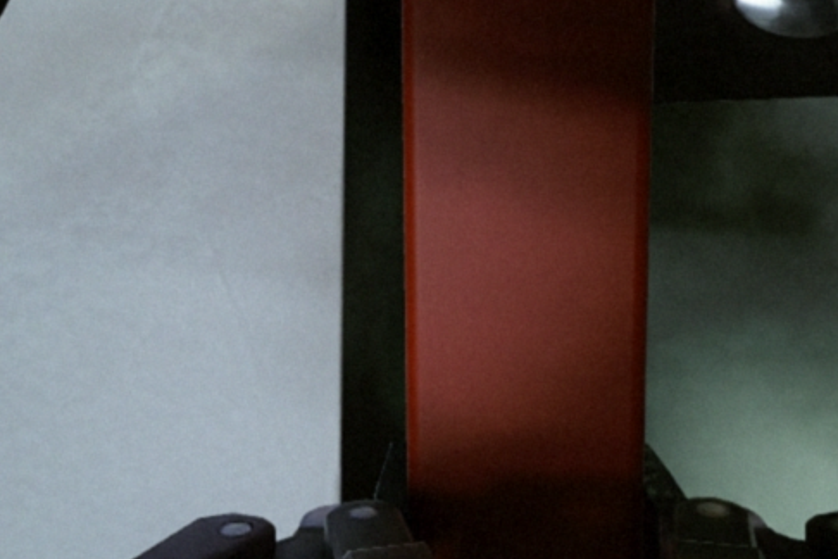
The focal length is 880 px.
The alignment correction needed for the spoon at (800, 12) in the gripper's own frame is 7 inches right and 6 inches up.
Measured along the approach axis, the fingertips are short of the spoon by 11 inches.
